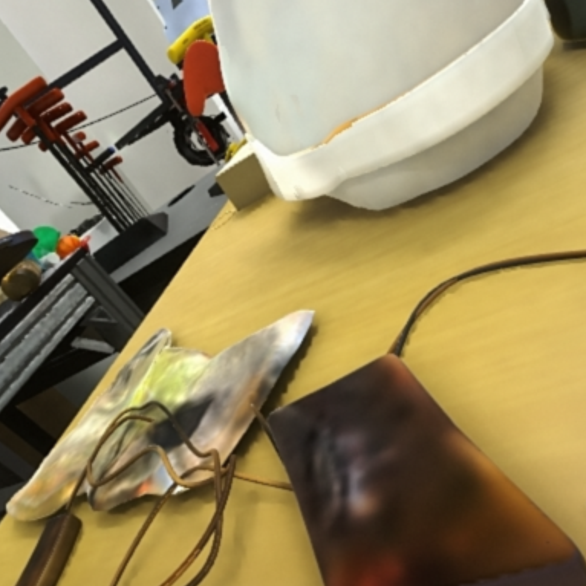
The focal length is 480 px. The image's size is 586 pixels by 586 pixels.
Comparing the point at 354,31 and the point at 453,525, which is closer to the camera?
the point at 453,525

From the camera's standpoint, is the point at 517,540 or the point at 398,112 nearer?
the point at 517,540

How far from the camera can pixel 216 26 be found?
0.30 m

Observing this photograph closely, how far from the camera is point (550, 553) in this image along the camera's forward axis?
0.09 m

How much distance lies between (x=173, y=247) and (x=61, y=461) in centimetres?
51.0

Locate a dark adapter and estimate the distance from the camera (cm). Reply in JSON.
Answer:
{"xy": [395, 516], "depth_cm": 10.9}

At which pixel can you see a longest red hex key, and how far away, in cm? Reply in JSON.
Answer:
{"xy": [37, 84], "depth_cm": 75.4}

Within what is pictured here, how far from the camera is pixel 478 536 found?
9.4 cm

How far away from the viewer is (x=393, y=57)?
231 millimetres

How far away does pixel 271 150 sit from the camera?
1.076 ft

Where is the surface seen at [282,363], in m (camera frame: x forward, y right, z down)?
(0.207, -0.005, 0.032)

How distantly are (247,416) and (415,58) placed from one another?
173 mm

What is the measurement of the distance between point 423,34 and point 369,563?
0.21 meters

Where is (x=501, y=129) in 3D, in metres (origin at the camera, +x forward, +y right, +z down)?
(0.261, 0.104, -0.080)

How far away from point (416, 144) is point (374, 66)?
1.61 inches

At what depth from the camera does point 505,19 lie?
0.753 ft

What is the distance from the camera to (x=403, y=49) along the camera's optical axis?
0.747ft

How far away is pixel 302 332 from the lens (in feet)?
0.73

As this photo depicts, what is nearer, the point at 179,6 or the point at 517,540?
the point at 517,540
